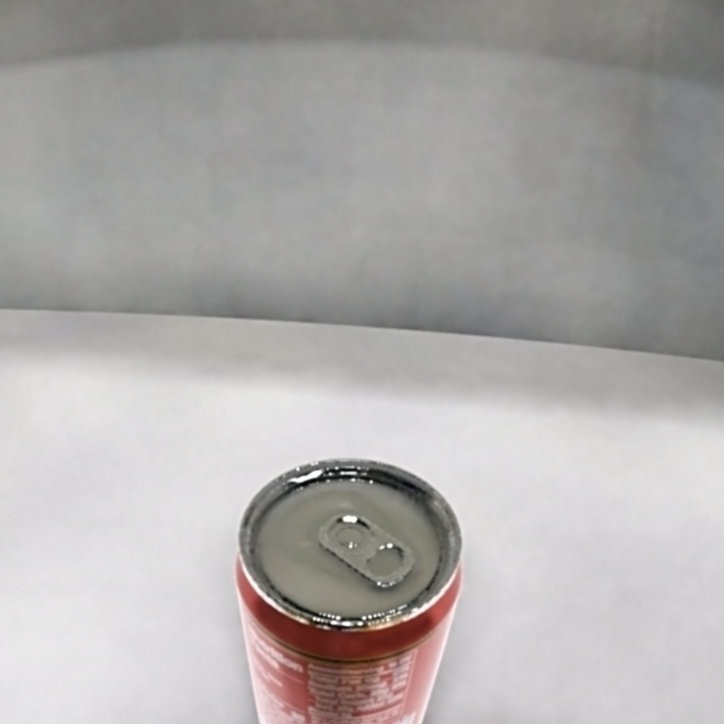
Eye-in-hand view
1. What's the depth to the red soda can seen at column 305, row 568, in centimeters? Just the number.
14.1
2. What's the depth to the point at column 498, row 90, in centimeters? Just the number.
35.0
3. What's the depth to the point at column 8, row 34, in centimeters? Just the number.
34.1
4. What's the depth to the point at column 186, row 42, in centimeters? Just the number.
34.6
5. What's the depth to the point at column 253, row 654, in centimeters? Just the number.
15.1
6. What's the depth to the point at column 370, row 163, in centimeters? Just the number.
38.2
